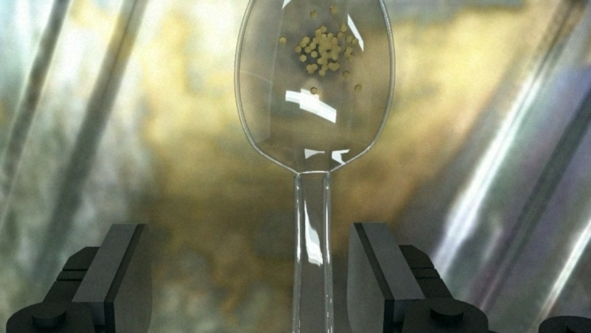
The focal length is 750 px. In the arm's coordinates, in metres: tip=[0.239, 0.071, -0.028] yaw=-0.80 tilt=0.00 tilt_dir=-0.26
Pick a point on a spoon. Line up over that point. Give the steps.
Spoon: pixel (338, 113)
Going straight down, the gripper lands at: (249, 238)
Gap right in the picture ~ 0.019 m
Gap up in the picture ~ 0.030 m
Picture right, in the arm's axes = (cos(yaw), sin(yaw)) = (cos(-0.80), sin(-0.80)) = (0.697, -0.717)
Picture up, in the arm's axes = (-sin(yaw), cos(yaw)) = (0.717, 0.697)
Move = gap right * picture right + gap up * picture up = 0.019 * (0.697, -0.717) + 0.030 * (0.717, 0.697) = (0.035, 0.007) m
New position = tip + move = (0.239, 0.071) + (0.035, 0.007) = (0.274, 0.078) m
Distance to move = sqrt(0.035**2 + 0.007**2) = 0.036 m
Lined up before the move (within 0.02 m)? 0.036 >= 0.02, so no
